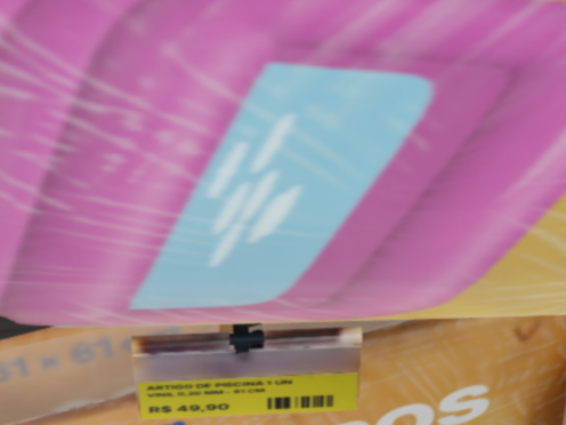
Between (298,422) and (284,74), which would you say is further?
(298,422)

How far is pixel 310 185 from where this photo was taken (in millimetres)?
373

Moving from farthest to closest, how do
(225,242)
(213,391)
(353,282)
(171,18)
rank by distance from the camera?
1. (213,391)
2. (353,282)
3. (225,242)
4. (171,18)

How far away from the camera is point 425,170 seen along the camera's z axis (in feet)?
1.212

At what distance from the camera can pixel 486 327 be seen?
3.453 feet

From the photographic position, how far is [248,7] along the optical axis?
0.308 metres

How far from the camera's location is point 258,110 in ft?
1.120

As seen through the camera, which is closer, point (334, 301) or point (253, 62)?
point (253, 62)

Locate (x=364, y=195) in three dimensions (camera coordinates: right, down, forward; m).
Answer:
(0.011, -0.002, 0.379)

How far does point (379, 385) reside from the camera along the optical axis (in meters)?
1.059

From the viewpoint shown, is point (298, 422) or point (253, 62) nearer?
point (253, 62)

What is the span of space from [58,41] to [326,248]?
9.6cm

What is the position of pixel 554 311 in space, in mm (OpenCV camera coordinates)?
(47, 17, 467)

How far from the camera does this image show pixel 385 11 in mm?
311

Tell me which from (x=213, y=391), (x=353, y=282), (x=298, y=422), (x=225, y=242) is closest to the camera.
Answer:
(x=225, y=242)

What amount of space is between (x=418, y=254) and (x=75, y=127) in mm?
82

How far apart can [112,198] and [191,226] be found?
0.060 ft

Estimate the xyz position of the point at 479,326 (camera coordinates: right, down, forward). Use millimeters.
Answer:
(76, 44, 1051)

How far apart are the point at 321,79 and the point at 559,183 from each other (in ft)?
0.198

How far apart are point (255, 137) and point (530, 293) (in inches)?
4.07

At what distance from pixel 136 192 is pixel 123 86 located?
1.70 inches

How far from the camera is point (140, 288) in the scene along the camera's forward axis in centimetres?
42.4

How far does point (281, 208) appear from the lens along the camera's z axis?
0.383m
